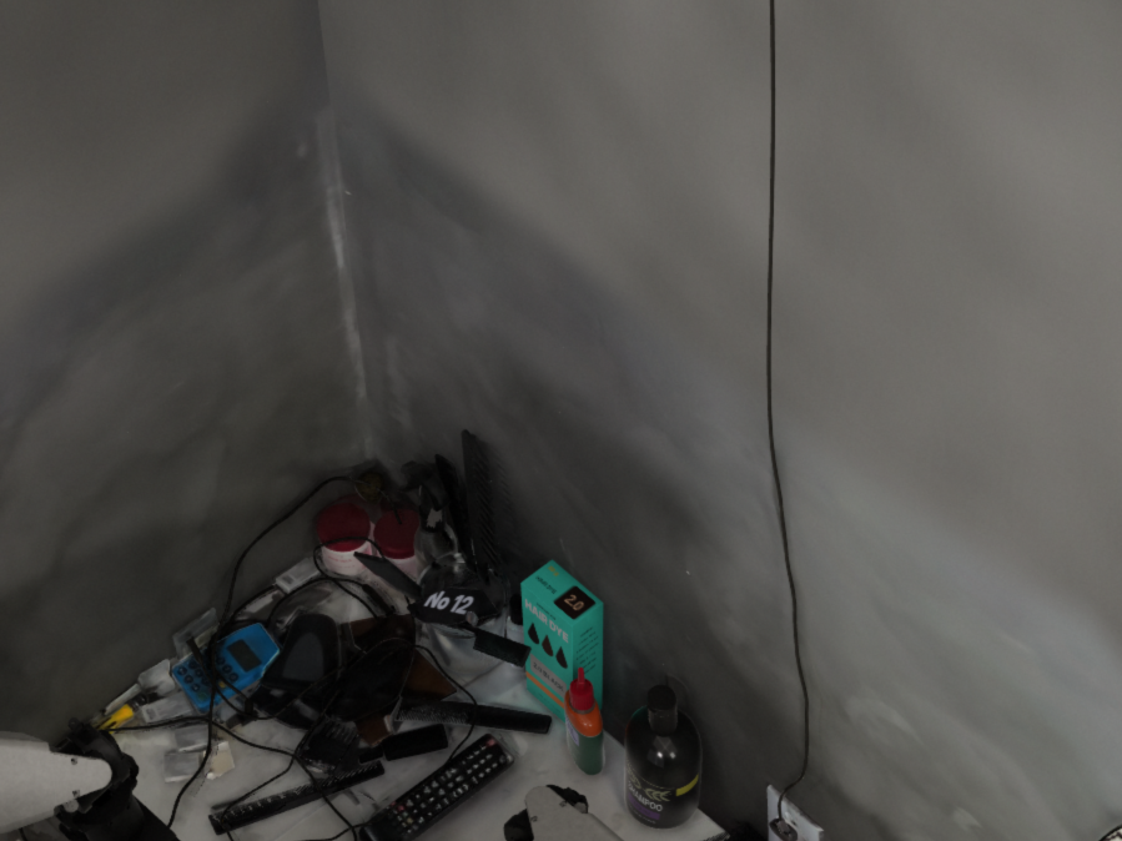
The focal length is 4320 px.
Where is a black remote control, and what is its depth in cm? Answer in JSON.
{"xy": [378, 834], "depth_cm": 433.2}
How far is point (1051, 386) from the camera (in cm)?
337.7
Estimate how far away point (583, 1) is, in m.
3.58
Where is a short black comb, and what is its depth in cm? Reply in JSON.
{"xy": [397, 745], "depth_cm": 441.3}
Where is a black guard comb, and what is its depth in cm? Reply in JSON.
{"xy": [326, 758], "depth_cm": 440.4}
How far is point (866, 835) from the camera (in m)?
4.14
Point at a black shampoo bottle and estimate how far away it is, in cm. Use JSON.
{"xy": [665, 766], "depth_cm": 426.6}
